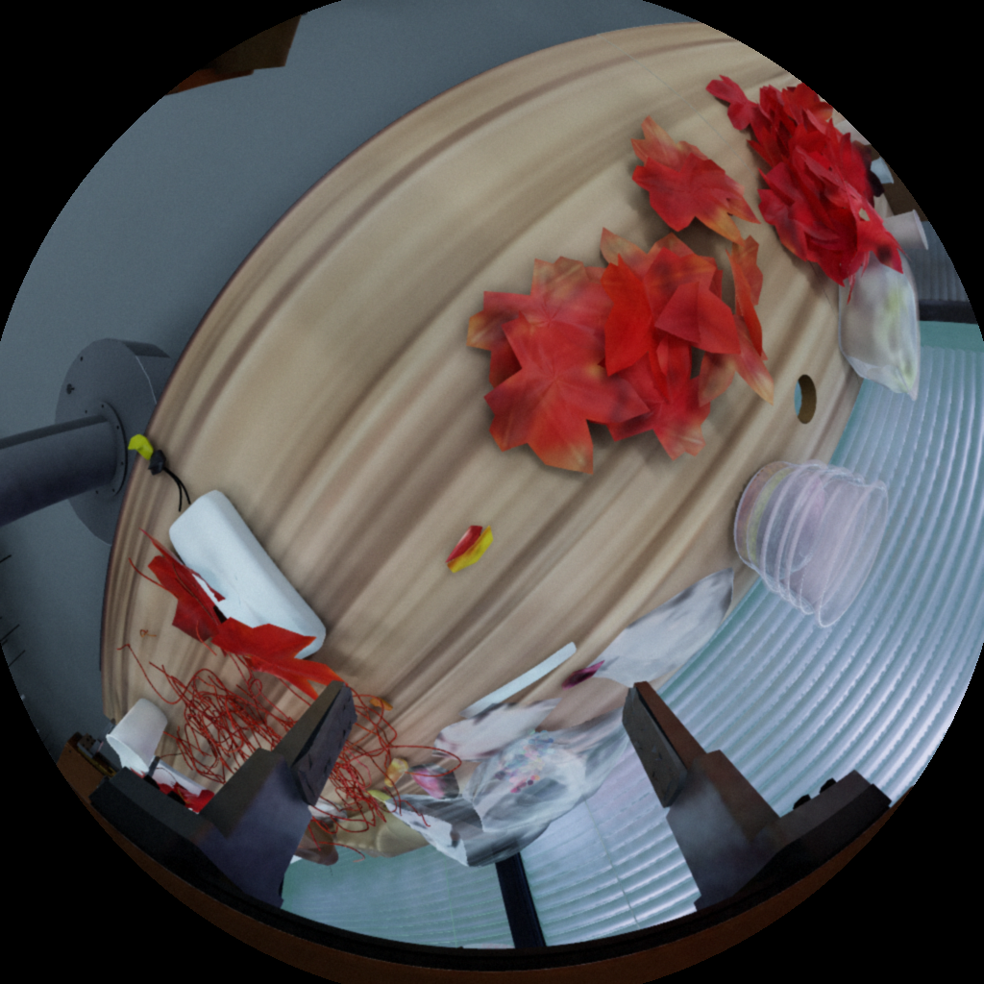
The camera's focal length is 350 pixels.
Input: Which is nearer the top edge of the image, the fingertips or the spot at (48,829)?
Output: the fingertips
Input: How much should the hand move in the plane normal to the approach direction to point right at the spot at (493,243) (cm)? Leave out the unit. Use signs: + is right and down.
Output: 0.2, -23.2
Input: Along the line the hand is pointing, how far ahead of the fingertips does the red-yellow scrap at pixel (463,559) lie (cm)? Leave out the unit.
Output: 17.1
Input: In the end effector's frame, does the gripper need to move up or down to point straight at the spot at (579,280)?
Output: up
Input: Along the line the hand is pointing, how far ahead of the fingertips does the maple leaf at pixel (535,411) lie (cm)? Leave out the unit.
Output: 14.1
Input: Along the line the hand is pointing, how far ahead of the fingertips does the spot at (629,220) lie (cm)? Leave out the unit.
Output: 14.7
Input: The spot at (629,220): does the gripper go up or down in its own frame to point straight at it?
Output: up
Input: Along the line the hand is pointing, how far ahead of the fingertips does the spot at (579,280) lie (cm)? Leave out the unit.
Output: 13.1
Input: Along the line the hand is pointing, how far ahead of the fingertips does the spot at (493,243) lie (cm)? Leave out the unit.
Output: 13.6
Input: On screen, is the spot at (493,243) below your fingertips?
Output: no
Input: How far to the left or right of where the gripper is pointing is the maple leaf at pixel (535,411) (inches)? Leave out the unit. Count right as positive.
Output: 1.1
